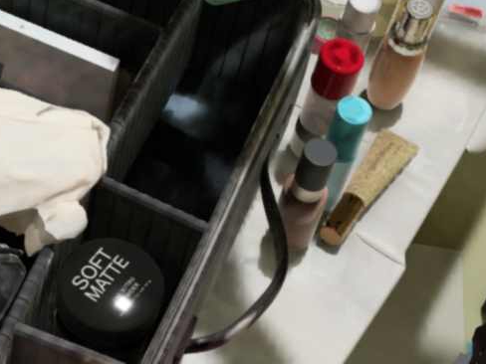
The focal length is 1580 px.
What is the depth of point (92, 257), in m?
1.128
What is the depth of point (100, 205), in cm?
117.9
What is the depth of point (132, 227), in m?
1.181
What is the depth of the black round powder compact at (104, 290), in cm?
109.7
